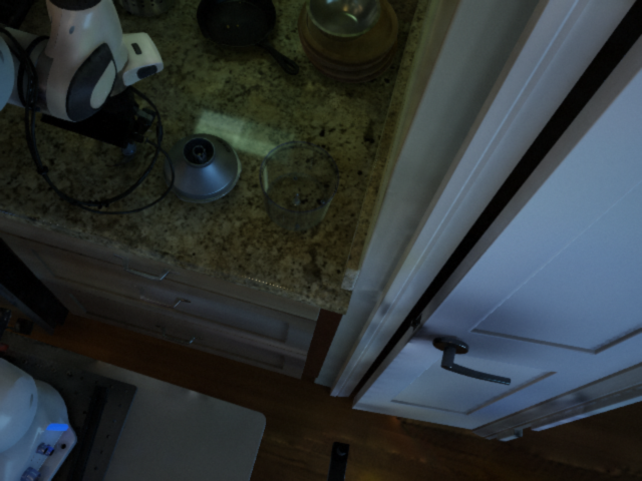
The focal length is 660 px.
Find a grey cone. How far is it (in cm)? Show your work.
Position in the image: (216, 174)
Edges: (202, 133), (208, 202)
Span in pixels = √((208 - 202)² + (202 - 133)²) = 69 px
Physical span ≈ 12.8 cm
Distance = focal length × physical span / span in pixels = 660 × 12.8 / 69 = 122.4 cm
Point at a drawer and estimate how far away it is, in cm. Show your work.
Position in the image: (199, 332)
Edges: (55, 296), (303, 367)
Span in pixels = √((303 - 55)² + (367 - 296)²) = 258 px
Physical span ≈ 67.6 cm
Distance = focal length × physical span / span in pixels = 660 × 67.6 / 258 = 172.9 cm
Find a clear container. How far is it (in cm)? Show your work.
Position in the image: (301, 198)
Edges: (277, 225), (313, 144)
Span in pixels = √((313 - 277)² + (225 - 144)²) = 89 px
Physical span ≈ 15.5 cm
Distance = focal length × physical span / span in pixels = 660 × 15.5 / 89 = 114.9 cm
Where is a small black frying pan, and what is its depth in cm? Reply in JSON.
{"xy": [239, 33], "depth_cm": 132.7}
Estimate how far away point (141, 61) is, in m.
0.97
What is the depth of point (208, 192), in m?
1.14
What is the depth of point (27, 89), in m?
0.81
